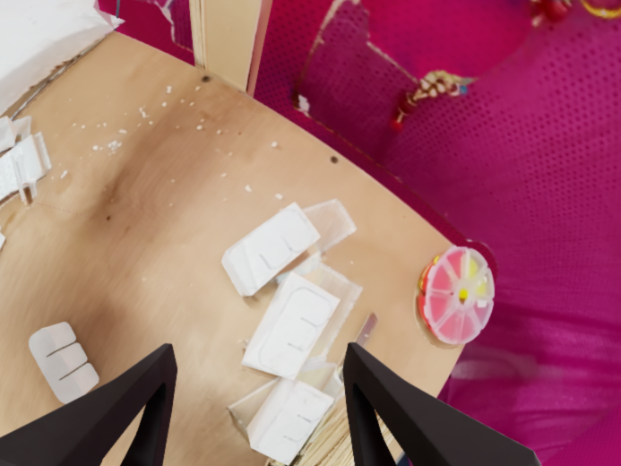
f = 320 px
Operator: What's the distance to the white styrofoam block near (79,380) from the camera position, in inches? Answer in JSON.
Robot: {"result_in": 8.0}
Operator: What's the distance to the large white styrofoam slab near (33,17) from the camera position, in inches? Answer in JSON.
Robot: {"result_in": 8.1}
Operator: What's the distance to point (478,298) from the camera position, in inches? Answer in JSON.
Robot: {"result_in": 13.2}
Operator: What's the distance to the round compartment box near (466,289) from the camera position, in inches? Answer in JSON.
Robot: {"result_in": 13.0}
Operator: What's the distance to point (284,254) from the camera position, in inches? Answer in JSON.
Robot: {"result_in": 10.0}
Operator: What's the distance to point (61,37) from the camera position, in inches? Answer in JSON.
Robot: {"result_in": 8.8}
